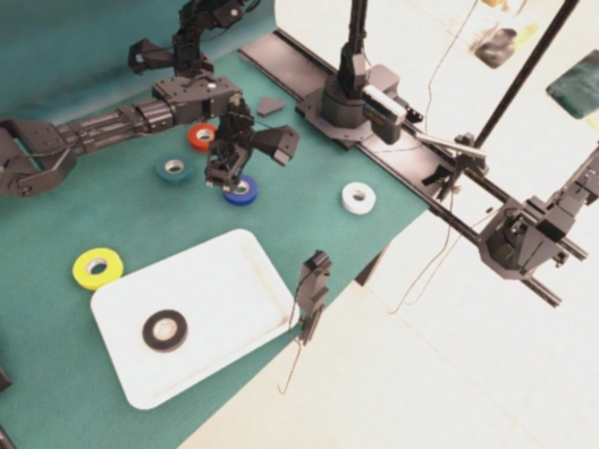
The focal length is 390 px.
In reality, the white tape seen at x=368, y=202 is 7.3 centimeters wide.
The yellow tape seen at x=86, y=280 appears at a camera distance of 69.0 centimeters.
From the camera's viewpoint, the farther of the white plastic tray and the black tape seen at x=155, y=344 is the white plastic tray.
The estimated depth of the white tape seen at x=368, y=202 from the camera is 90.2 centimeters.
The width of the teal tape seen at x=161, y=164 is 7.3 centimeters.
